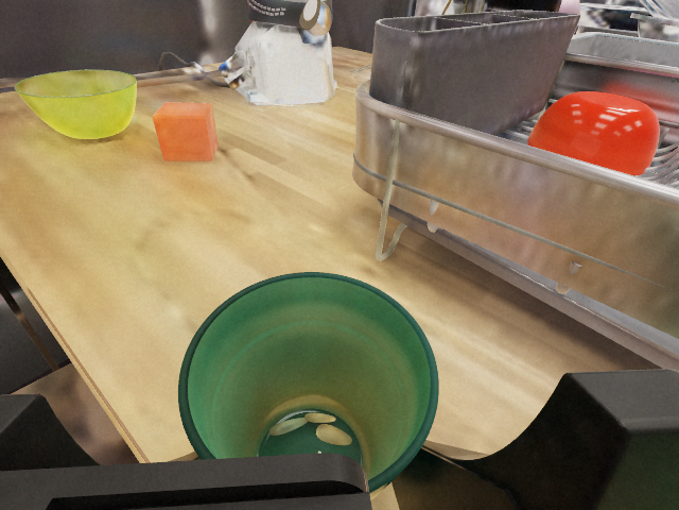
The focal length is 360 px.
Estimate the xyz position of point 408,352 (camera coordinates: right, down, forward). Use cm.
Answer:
(2.4, 3.3, 12.3)

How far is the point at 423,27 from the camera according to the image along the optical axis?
273mm

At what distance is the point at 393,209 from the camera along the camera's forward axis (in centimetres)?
26.0

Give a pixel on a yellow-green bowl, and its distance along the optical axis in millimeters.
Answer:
[114, 95], 407 millimeters

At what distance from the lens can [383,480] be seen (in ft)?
0.27

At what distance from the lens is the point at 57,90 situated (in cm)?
45.5

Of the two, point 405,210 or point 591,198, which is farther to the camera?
point 405,210

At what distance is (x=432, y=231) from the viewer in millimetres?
240

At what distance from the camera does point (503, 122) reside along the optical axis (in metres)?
0.35

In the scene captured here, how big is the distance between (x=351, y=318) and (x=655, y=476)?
0.335 ft

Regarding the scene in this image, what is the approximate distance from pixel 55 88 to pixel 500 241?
552 millimetres

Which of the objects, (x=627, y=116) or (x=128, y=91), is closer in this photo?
(x=627, y=116)

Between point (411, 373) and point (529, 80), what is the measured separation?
0.35m

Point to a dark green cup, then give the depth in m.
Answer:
(242, 379), 0.140 m

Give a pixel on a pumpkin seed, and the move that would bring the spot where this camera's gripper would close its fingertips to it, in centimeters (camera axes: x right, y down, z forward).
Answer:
(331, 434), offset (0.9, 0.7, 2.0)

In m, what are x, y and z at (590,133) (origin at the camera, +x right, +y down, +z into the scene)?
(0.220, -0.107, 0.314)

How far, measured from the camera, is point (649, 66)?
0.35 metres

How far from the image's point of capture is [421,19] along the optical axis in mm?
267

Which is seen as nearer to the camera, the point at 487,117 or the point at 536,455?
the point at 536,455

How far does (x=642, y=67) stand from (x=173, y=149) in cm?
48.9

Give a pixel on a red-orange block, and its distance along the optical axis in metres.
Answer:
[173, 119], 0.376 metres
